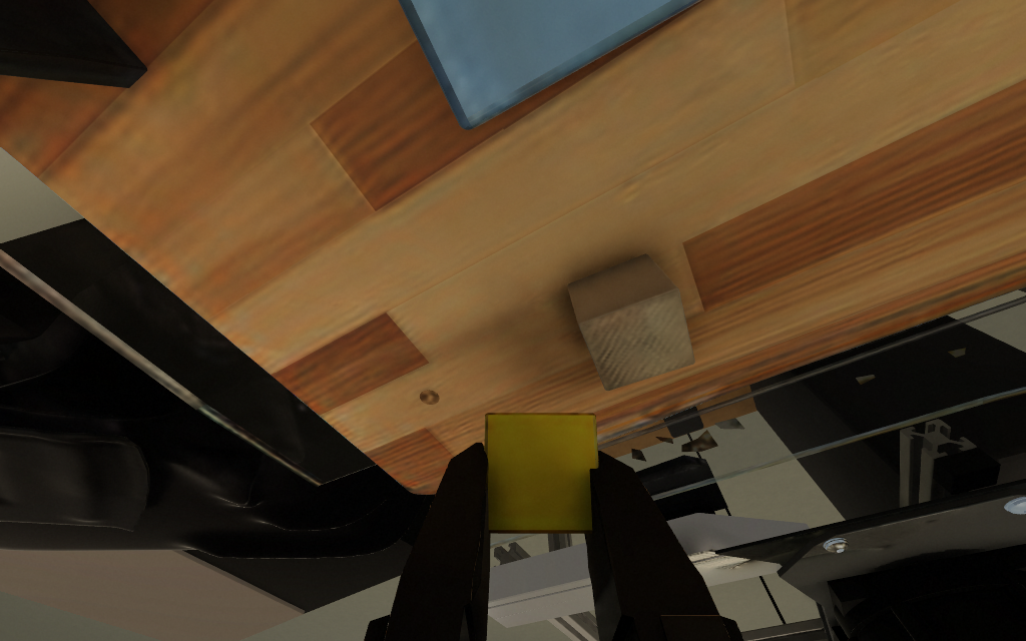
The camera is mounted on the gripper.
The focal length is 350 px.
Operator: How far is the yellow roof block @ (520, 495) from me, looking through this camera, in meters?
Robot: roughly 0.087 m
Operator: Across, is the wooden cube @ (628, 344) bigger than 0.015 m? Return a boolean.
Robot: true
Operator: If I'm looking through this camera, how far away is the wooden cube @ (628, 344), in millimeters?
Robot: roughly 108 mm
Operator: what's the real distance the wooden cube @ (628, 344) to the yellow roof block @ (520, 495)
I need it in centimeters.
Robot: roughly 5.4 cm
